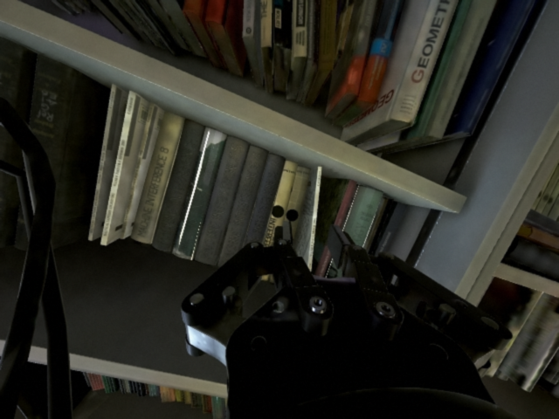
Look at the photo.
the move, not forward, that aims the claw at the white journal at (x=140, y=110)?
24.9cm to the left, 12.6cm up
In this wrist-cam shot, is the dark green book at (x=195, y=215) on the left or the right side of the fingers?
Left
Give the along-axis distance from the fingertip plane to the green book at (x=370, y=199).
13.9cm
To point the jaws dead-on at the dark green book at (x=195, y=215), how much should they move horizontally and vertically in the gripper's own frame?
19.1cm to the left, 5.2cm down
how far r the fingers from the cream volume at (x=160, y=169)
31.1cm
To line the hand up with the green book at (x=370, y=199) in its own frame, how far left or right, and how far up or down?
12.3cm to the right, 1.1cm down
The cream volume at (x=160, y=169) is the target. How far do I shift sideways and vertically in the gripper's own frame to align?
25.0cm to the left, 3.1cm up
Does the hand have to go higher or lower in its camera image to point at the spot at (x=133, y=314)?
Down
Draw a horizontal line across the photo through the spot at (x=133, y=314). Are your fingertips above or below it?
Above
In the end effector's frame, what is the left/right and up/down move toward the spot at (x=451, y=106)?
22.7cm to the right, 13.0cm up
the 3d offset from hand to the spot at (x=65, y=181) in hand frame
36.7cm to the left, 2.1cm up, 12.5cm forward
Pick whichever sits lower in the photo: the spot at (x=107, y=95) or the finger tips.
The finger tips
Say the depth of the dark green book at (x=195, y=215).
34.5cm
